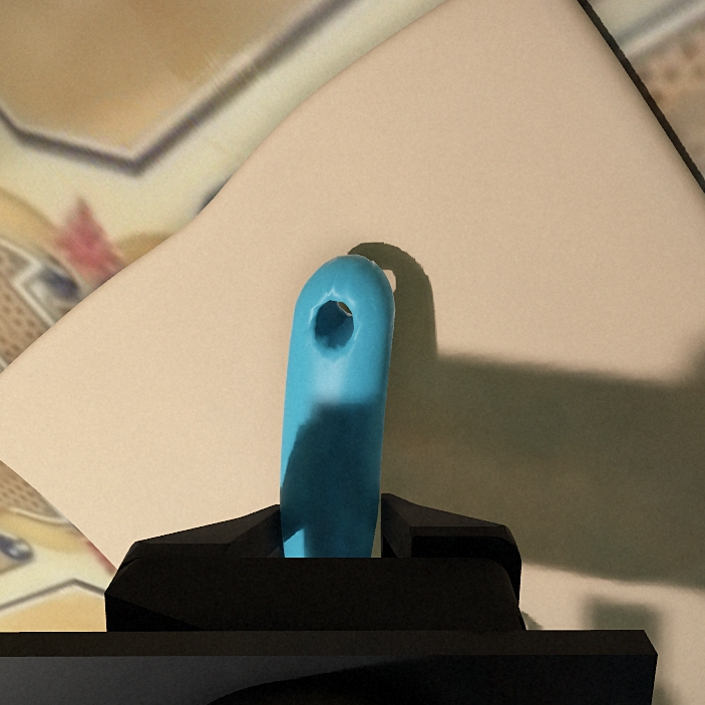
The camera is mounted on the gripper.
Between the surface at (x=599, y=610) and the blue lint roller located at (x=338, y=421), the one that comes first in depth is the blue lint roller located at (x=338, y=421).
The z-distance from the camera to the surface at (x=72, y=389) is 26.6 centimetres.
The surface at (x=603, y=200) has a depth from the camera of 17.4 centimetres.
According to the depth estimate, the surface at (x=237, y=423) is 25.0 centimetres from the camera.
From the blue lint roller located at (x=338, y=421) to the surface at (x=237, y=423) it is 7.3 centimetres.
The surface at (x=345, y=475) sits 18.9 centimetres from the camera.
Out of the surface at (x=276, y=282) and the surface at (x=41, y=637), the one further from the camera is the surface at (x=276, y=282).
